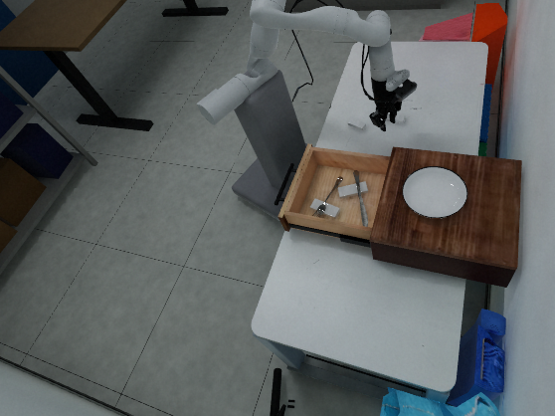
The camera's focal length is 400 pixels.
Q1. Before the grasp: does the white plate fit within a 0.09 m grip aperture? Answer yes or no.
A1. No

Q2. Depth estimate for the brown wooden drawer box at (490, 214), please. [meters]
A2. About 1.096 m

